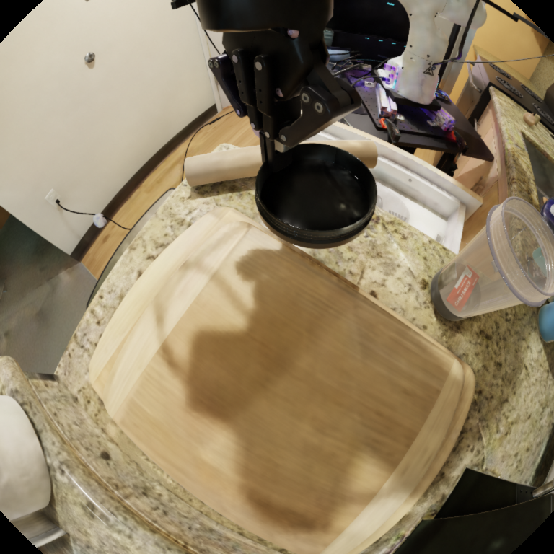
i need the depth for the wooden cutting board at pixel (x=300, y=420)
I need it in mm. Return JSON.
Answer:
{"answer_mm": 212}
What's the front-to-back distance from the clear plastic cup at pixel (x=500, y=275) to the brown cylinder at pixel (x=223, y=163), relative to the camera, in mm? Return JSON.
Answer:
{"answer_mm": 171}
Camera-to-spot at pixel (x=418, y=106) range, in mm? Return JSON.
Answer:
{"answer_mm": 533}
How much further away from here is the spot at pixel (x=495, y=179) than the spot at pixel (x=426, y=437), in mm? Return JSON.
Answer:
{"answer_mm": 309}
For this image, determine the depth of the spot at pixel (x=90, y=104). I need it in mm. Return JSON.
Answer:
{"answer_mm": 825}
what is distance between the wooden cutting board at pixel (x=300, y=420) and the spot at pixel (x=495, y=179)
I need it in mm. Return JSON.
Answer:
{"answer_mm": 818}
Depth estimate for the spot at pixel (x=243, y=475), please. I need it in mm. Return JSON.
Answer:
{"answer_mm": 192}
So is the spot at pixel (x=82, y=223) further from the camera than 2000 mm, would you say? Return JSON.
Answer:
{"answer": false}
